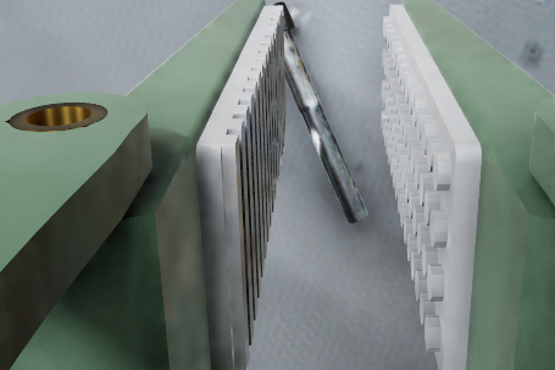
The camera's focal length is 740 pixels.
fingertips—the metal rod at [337, 161] distance? 0.04m
